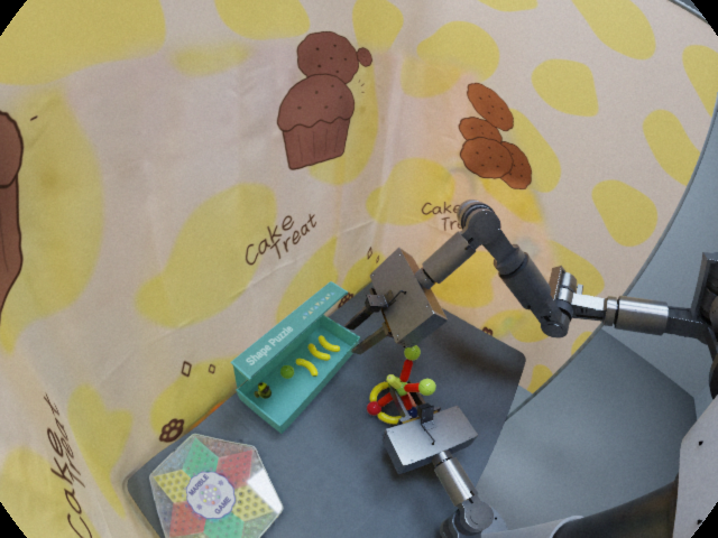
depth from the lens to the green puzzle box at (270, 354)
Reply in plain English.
It's roughly 51.0 cm from the lens.
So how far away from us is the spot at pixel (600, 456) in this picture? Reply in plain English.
Looks like 112.7 cm.
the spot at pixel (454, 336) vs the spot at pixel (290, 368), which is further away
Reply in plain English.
That would be the spot at pixel (454, 336).
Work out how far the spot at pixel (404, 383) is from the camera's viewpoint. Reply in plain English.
It's 59.3 cm away.
